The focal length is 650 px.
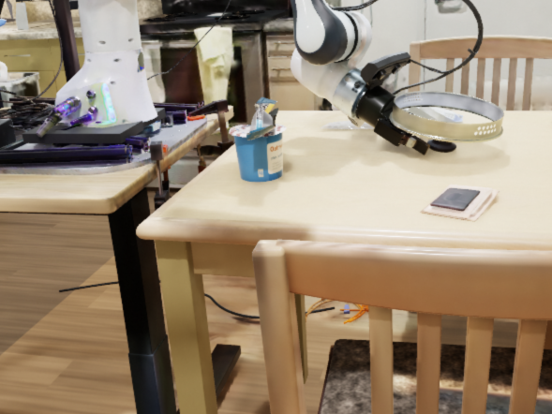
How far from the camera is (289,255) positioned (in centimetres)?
61.2

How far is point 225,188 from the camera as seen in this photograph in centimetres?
108.4

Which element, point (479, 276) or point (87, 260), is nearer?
point (479, 276)

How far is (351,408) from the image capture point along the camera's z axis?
1.02 meters

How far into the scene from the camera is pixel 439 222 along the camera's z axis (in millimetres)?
895

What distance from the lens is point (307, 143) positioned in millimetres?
1318

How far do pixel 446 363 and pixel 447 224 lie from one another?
13.27 inches

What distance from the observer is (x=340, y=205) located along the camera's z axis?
3.211 ft

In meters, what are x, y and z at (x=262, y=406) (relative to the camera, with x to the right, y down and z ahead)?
(-0.035, 0.538, 1.758)

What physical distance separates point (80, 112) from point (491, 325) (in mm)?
975

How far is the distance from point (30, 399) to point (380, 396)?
1.48m

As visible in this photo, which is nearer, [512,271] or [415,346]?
[512,271]

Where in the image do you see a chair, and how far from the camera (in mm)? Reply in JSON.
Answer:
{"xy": [504, 380], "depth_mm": 1057}

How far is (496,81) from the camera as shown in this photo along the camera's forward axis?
1936mm

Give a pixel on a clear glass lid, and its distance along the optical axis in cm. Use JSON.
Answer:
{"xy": [482, 121], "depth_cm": 123.4}

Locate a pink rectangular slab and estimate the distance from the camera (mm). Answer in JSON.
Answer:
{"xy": [466, 202], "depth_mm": 919}

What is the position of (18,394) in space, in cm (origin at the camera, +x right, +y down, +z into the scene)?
(-73.4, 53.6, 188.3)

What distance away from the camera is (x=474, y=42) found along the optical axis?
193.2cm

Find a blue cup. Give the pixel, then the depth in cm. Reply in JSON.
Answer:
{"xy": [256, 153], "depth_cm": 108.3}

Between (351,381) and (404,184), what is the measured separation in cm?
33.9

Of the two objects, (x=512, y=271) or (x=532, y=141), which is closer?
(x=512, y=271)
